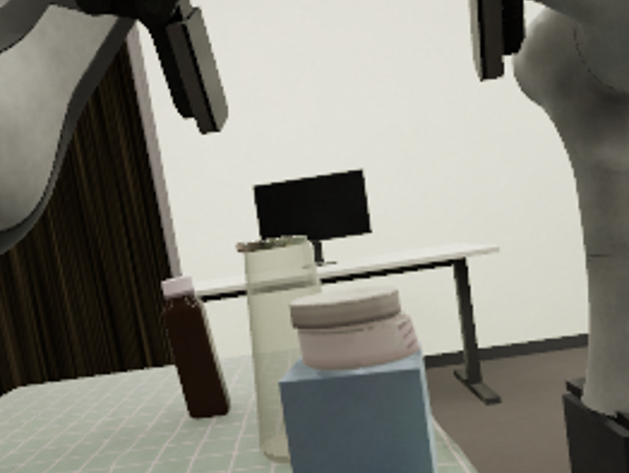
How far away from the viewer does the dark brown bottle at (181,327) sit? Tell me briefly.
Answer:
Depth: 76.8 centimeters.
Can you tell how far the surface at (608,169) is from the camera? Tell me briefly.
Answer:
Approximately 59.5 centimeters.
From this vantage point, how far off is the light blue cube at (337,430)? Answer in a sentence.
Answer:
The light blue cube at (337,430) sits about 33.6 centimeters away.
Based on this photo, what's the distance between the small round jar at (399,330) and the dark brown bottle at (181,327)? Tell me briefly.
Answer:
~46.8 centimeters
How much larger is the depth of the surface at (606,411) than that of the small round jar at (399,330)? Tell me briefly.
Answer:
Roughly 25.4 centimeters.
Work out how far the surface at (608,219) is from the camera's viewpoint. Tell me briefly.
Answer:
Depth: 60.0 centimeters.
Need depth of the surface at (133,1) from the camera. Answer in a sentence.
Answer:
That's 21.1 centimeters.
